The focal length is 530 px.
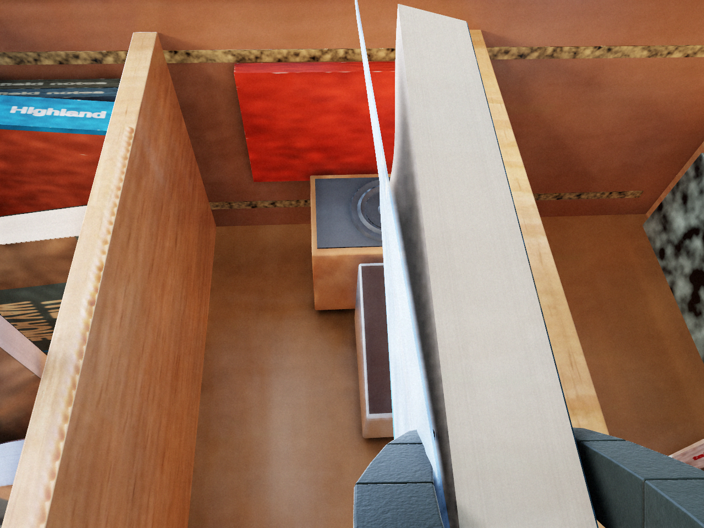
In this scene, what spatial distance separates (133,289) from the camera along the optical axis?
413 mm

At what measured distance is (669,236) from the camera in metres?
0.672

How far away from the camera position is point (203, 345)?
25.50 inches

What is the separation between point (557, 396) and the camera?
0.430 ft

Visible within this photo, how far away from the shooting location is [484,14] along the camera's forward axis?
1.661 feet

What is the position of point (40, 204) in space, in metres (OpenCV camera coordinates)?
(-0.339, -0.065, 0.580)

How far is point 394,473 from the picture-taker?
0.111 m

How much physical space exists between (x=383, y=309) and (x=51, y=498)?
350mm

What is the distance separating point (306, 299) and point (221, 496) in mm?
253

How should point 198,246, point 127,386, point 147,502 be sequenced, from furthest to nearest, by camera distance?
point 198,246 → point 147,502 → point 127,386

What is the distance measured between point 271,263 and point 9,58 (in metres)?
0.365

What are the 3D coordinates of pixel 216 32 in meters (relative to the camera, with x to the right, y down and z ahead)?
(-0.129, -0.220, 0.505)

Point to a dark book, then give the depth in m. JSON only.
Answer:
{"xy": [17, 82], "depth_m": 0.532}

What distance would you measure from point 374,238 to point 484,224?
16.85 inches

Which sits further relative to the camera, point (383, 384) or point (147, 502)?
point (383, 384)

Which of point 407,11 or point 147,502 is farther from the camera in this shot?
point 147,502

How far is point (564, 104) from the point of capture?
1.991ft

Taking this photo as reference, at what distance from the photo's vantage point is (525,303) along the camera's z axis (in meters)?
0.146
